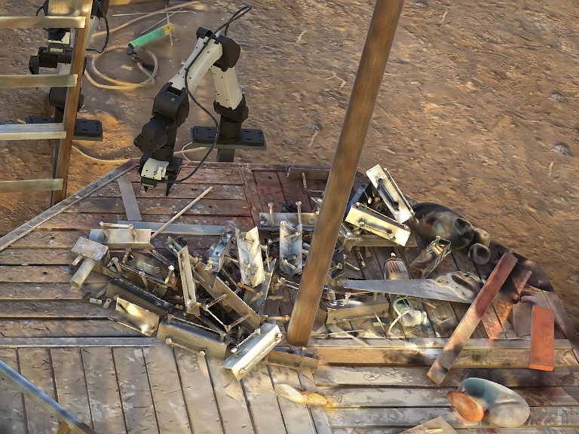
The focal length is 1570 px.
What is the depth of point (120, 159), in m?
5.481
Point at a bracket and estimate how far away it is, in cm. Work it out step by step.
Pixel: (399, 210)
Edges: (372, 167), (407, 220)
Apparent span = √((407 - 372)² + (220 - 167)²) = 64 px
Real span ≈ 17.2 cm
Depth = focal length · real span / apparent span = 1570 · 17.2 / 64 = 421.9 cm
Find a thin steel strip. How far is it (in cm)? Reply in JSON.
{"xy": [129, 198], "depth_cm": 411.5}
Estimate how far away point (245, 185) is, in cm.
426.1
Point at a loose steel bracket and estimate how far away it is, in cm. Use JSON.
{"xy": [420, 267], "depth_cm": 402.8}
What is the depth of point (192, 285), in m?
3.718
